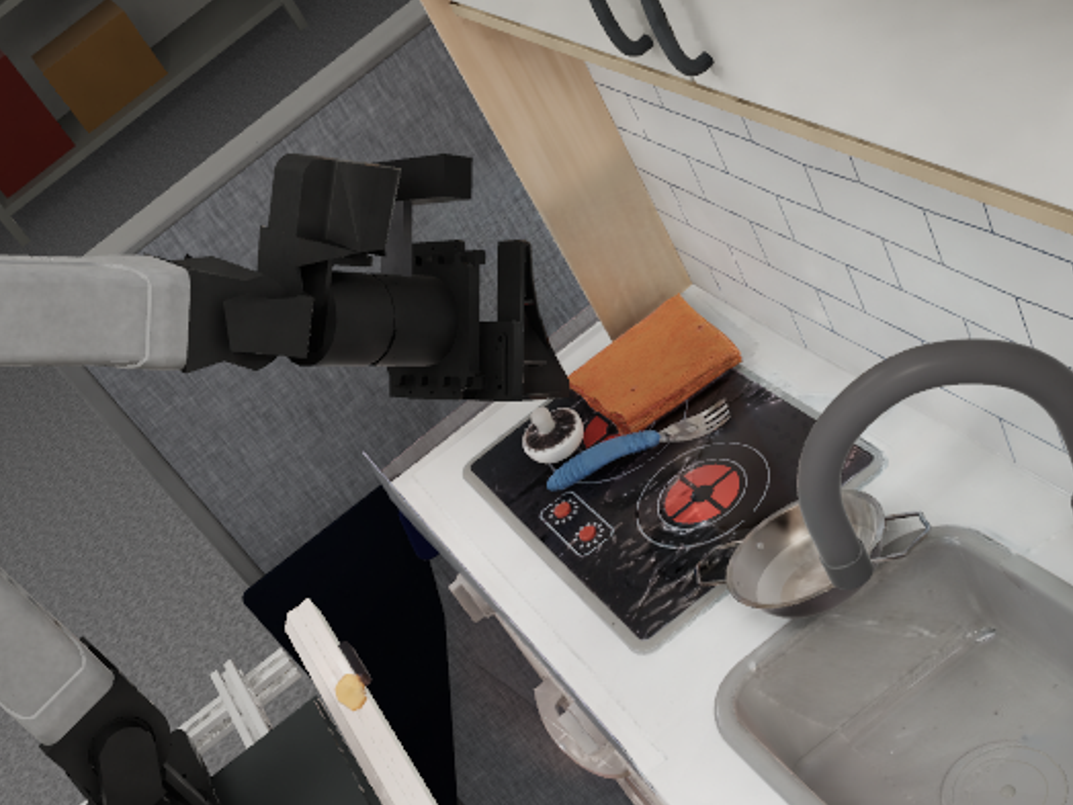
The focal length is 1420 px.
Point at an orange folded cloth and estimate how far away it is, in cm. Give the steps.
Pixel: (684, 345)
Edges: (598, 411), (712, 325)
Size in pixels = sqrt((712 - 598)^2 + (411 - 325)^2) = 143 px
Physical size: about 10.1 cm
Depth = focal length * physical size / size in pixels = 1420 * 10.1 / 143 = 100.3 cm
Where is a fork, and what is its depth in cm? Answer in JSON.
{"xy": [631, 441], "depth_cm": 97.4}
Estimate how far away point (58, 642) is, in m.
0.804
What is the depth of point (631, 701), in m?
0.842
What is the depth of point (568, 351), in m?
1.120
